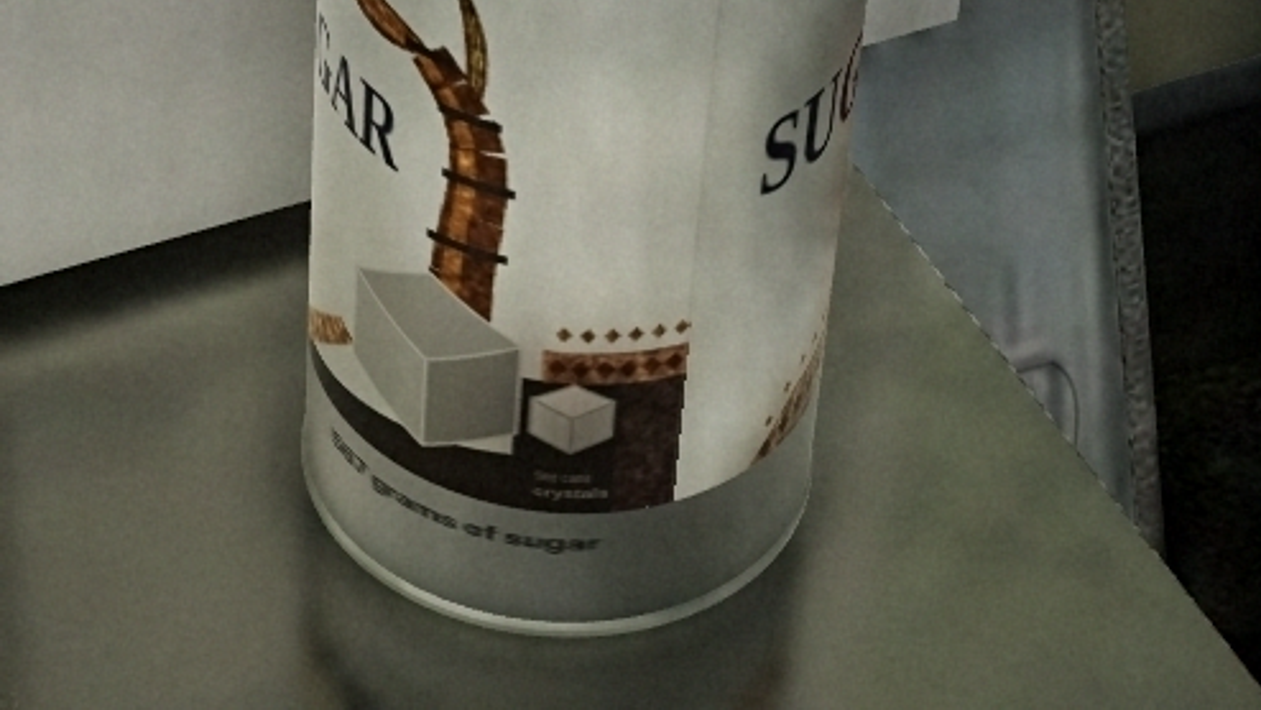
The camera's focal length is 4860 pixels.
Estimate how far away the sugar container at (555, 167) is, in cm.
67.6
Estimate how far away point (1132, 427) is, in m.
1.291
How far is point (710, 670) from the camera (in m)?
0.705
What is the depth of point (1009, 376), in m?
0.758
